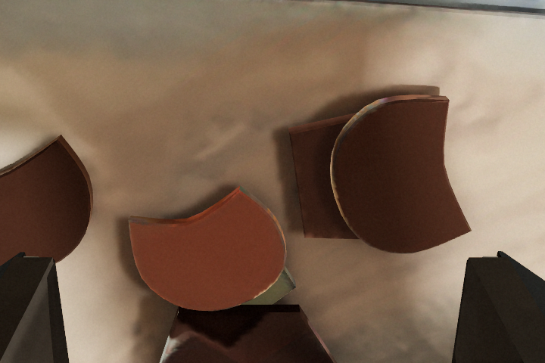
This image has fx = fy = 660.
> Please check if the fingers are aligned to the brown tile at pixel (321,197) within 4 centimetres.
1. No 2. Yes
2. Yes
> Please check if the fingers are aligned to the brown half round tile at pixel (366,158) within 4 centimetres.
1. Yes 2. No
1. Yes
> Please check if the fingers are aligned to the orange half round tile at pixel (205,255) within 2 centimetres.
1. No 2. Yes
1. No
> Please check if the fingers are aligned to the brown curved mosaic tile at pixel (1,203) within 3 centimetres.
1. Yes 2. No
2. No
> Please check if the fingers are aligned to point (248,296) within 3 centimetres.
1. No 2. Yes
1. No
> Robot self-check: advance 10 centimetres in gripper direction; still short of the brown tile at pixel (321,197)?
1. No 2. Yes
1. No
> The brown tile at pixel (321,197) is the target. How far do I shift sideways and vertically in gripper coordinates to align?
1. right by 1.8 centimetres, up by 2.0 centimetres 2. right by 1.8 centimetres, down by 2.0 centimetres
2. right by 1.8 centimetres, down by 2.0 centimetres
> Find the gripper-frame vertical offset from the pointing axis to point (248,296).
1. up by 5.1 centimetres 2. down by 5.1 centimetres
2. down by 5.1 centimetres
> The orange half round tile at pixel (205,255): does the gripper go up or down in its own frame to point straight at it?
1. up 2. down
2. down
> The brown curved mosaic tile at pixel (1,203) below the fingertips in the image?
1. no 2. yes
1. no
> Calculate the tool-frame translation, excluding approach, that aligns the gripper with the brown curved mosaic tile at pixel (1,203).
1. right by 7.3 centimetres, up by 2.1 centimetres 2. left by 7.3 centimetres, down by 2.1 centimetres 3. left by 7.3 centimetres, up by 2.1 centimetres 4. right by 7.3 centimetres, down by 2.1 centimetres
2. left by 7.3 centimetres, down by 2.1 centimetres
